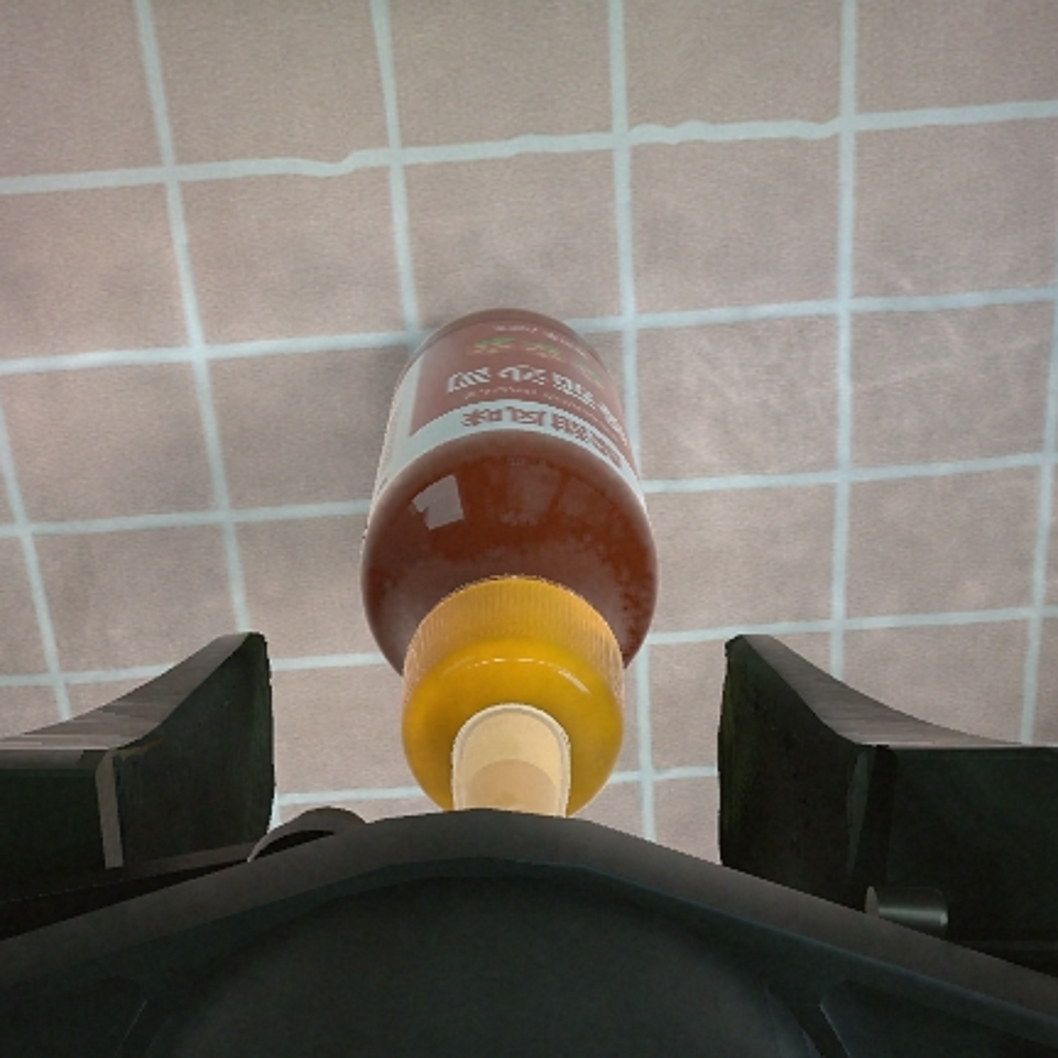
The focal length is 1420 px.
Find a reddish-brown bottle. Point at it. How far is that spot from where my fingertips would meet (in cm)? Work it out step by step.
Where the fingertips would meet: pixel (495, 711), depth ≈ 19.6 cm
Reddish-brown bottle: pixel (547, 437), depth ≈ 23.1 cm
Forward = object depth - fingertip depth = 23.1 - 19.6 = 3.5 cm
Right of the fingertips ≈ 0.8 cm
Down from the fingertips ≈ -4.0 cm
Total distance = √(forward² + right² + down²) = √(3.5² + 0.8² + (-4.0)²) = 5.4 cm
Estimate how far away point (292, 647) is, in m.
0.34
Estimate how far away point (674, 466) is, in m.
0.33
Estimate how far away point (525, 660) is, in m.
0.18
